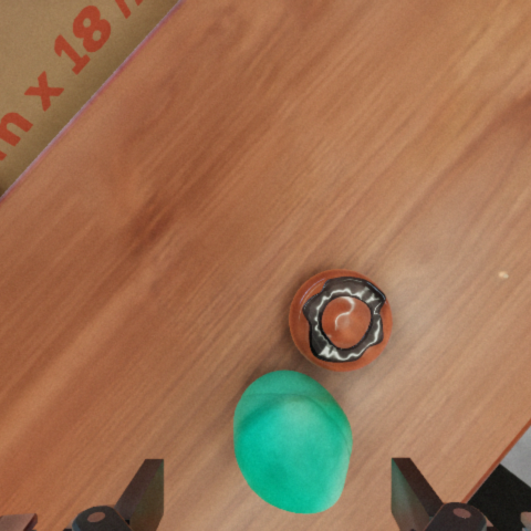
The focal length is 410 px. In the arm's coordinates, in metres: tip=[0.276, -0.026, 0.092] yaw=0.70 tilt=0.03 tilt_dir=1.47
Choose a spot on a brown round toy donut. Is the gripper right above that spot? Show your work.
Brown round toy donut: pixel (321, 324)
Where the gripper would land: (274, 439)
Offset right in the image ≈ 0.027 m
Offset up in the image ≈ 0.051 m
Image right, in the arm's axes = (cos(yaw), sin(yaw)) = (cos(0.70), sin(0.70)) = (0.765, 0.644)
Image up, in the arm's axes = (-sin(yaw), cos(yaw)) = (-0.644, 0.765)
Move = offset right · image right + offset up · image up = 0.027 · (0.765, 0.644) + 0.051 · (-0.644, 0.765) = (-0.012, 0.056) m
Target = tip + move = (0.276, -0.026) + (-0.012, 0.056) = (0.264, 0.030) m
Distance to move = √((-0.012)² + 0.056²) = 0.057 m
Lined up (within 0.02 m)? 0.057 ≥ 0.02, so no
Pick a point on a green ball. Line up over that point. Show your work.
Green ball: pixel (287, 447)
Where the gripper would land: (274, 439)
Offset right in the image ≈ 0.005 m
Offset up in the image ≈ -0.003 m
Image right, in the arm's axes = (cos(yaw), sin(yaw)) = (cos(0.70), sin(0.70)) = (0.765, 0.644)
Image up, in the arm's axes = (-sin(yaw), cos(yaw)) = (-0.644, 0.765)
Move = offset right · image right + offset up · image up = 0.005 · (0.765, 0.644) + (-0.003) · (-0.644, 0.765) = (0.006, 0.001) m
Target = tip + move = (0.276, -0.026) + (0.006, 0.001) = (0.282, -0.025) m
Distance to move = √(0.006² + 0.001²) = 0.006 m
Already lined up (within 0.02 m)? 0.006 < 0.02, so yes
